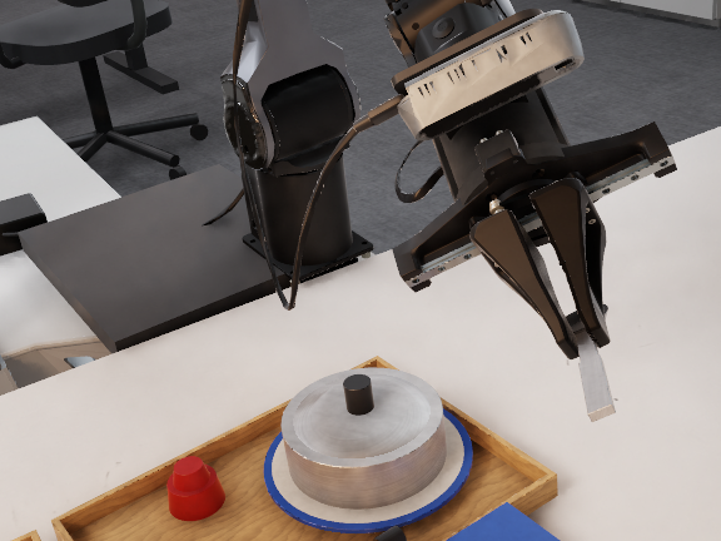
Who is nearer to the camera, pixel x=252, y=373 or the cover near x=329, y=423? the cover near x=329, y=423
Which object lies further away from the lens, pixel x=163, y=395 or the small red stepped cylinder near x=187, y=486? pixel x=163, y=395
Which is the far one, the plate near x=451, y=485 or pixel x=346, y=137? the plate near x=451, y=485
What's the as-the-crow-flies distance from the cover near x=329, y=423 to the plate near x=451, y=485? 7.6 centimeters
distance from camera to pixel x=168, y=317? 77.9 centimeters
